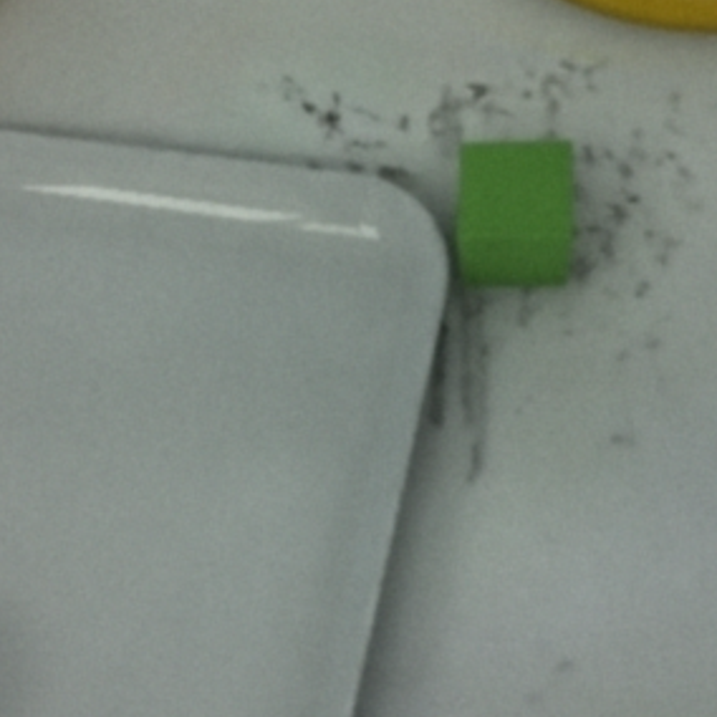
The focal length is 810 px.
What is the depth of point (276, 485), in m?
0.25
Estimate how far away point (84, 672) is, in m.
0.24
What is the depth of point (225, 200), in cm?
27.4
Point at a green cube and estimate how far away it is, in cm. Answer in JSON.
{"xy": [523, 220], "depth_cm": 23.4}
